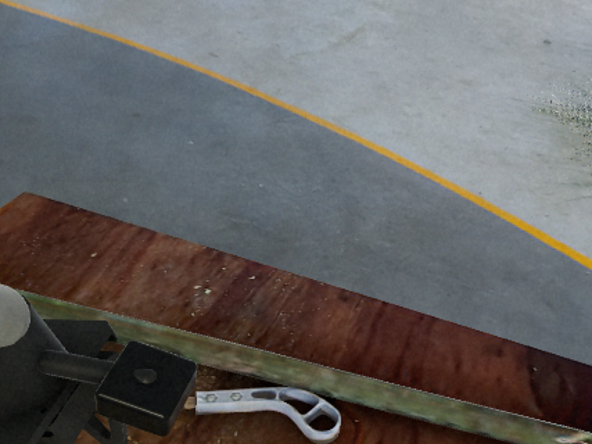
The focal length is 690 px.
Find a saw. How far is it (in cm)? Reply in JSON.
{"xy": [204, 407], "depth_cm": 60.4}
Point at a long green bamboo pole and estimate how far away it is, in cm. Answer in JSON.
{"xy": [338, 389], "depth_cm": 62.8}
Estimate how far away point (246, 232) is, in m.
2.020
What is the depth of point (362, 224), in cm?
214.7
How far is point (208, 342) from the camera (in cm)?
63.9
